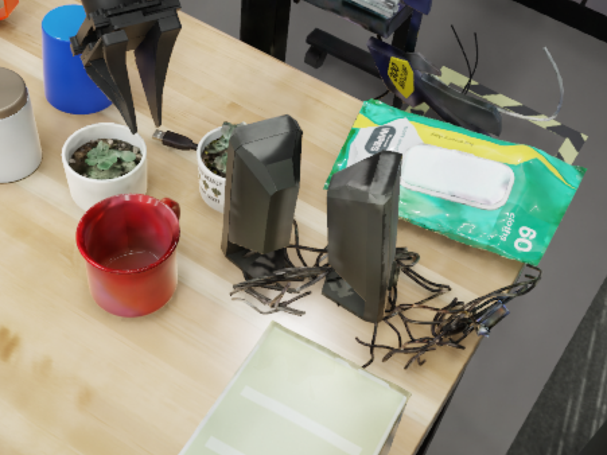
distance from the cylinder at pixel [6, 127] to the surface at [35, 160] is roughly 2.7in
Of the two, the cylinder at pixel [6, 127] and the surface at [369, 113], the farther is the surface at [369, 113].
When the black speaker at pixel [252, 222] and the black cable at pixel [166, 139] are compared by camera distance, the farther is the black cable.
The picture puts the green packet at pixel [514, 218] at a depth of 34.2in.
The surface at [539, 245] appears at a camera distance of 33.6in.
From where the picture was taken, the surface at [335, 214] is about 29.0in away.
